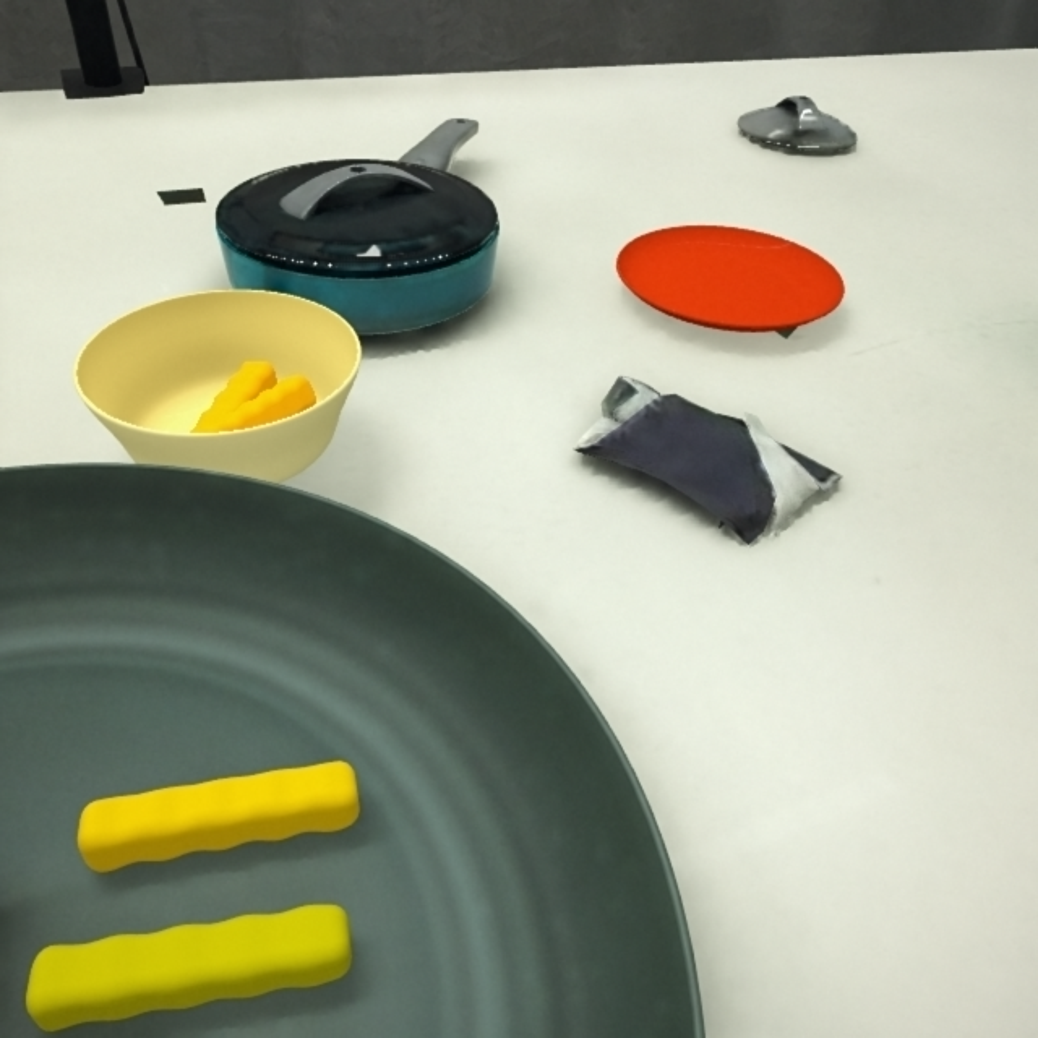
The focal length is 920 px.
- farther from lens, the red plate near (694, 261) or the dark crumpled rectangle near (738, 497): The red plate.
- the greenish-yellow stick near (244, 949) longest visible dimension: 53 mm.
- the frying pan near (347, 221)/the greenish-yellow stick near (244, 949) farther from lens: The frying pan.
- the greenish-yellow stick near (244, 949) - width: 13 mm.
